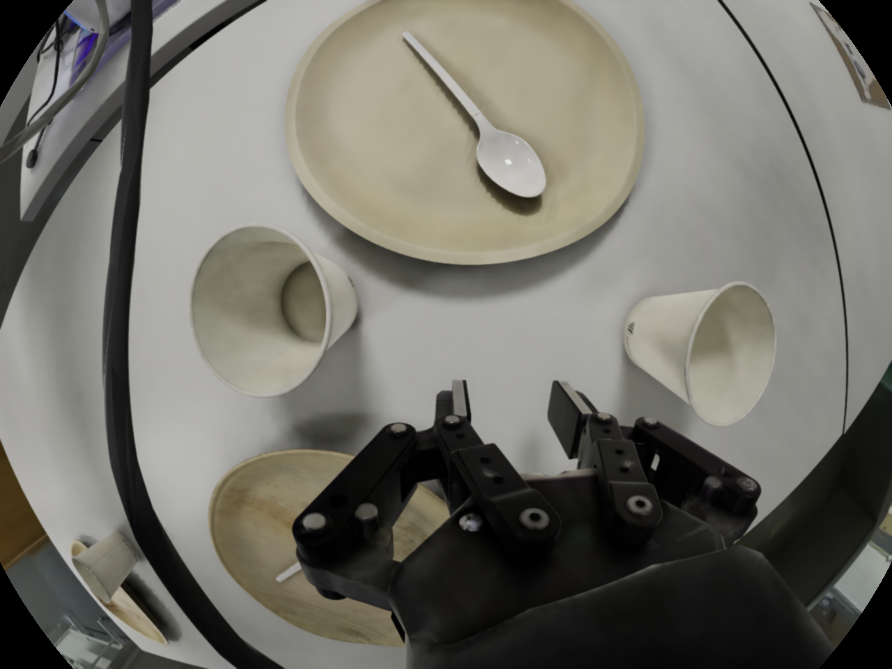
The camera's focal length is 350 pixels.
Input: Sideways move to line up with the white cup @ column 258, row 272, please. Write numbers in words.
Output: left: one hundred thirty-nine millimetres
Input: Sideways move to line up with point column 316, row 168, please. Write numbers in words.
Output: left: one hundred eleven millimetres
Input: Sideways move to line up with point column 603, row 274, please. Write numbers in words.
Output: right: eighty millimetres
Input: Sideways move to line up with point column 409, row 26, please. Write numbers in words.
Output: left: fifty-seven millimetres
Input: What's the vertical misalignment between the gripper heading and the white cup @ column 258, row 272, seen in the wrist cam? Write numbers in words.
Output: up: sixty millimetres
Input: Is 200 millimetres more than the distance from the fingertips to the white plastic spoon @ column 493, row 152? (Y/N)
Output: Y
